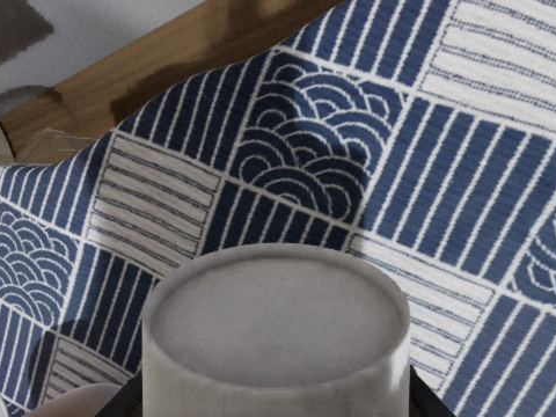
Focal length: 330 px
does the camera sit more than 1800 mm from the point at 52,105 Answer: No
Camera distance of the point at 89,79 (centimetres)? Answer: Around 110.6 cm
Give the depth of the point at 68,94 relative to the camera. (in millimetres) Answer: Around 1135 mm
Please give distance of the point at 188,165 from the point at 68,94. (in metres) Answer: Around 1.195 m
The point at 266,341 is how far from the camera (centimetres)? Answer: Around 6.2 cm
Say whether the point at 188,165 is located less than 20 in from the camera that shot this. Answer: Yes
